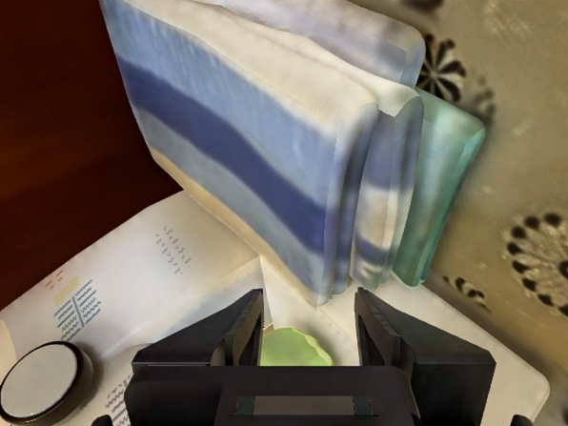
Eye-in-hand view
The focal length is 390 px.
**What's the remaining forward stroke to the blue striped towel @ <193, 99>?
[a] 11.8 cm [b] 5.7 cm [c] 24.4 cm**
[a] 11.8 cm

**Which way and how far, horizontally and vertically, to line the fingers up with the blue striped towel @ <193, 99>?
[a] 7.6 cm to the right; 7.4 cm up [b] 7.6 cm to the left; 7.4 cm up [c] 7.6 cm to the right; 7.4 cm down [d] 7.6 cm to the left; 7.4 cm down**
[b] 7.6 cm to the left; 7.4 cm up

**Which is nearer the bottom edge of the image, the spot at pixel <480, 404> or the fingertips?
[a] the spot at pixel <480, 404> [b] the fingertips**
[a] the spot at pixel <480, 404>

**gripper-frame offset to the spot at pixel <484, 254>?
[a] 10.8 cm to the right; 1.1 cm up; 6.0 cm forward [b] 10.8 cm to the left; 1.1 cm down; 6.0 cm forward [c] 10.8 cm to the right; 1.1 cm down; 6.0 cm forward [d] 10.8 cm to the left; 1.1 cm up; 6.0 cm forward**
[c] 10.8 cm to the right; 1.1 cm down; 6.0 cm forward

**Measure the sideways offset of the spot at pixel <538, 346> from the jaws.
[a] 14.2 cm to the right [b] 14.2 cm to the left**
[a] 14.2 cm to the right

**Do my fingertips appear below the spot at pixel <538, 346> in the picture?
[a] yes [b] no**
[b] no

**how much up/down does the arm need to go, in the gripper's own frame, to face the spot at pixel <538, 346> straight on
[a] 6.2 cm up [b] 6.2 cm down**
[b] 6.2 cm down

